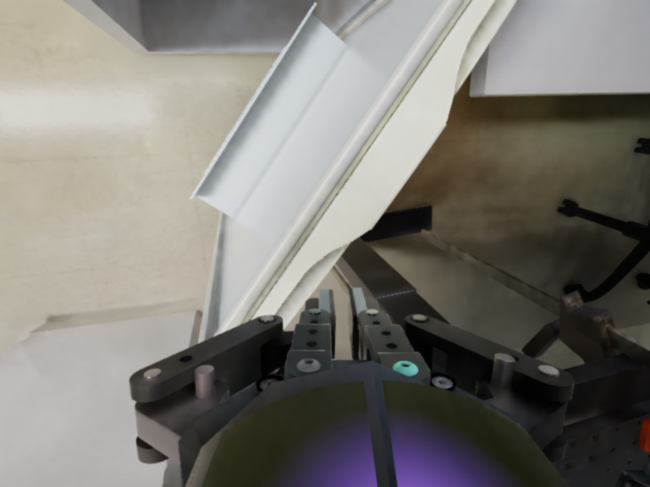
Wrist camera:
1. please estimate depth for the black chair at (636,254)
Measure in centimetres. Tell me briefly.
Maybe 131.9 cm.
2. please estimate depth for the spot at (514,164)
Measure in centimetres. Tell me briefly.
Maybe 125.3 cm.
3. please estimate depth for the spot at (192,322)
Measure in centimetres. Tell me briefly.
Maybe 106.9 cm.
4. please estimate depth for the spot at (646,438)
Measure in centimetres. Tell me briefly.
Maybe 34.0 cm.
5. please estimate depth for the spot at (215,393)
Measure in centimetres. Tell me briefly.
Maybe 11.1 cm.
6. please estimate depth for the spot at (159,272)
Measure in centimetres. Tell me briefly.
Maybe 108.6 cm.
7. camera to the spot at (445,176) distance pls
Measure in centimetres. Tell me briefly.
Maybe 120.7 cm.
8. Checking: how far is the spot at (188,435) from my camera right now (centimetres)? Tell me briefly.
Somewhere near 8.7 cm.
